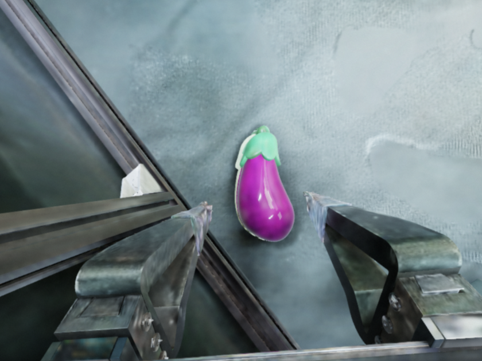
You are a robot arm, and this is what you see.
(1) Left or right: where is the surface at (119,146) relative to the jaws?
Solution: left
(2) Need to know: does aligning with the surface at (302,44) require a leftward move of the jaws?
Solution: no
(3) please estimate depth for the surface at (302,44)
Solution: 18.3 centimeters
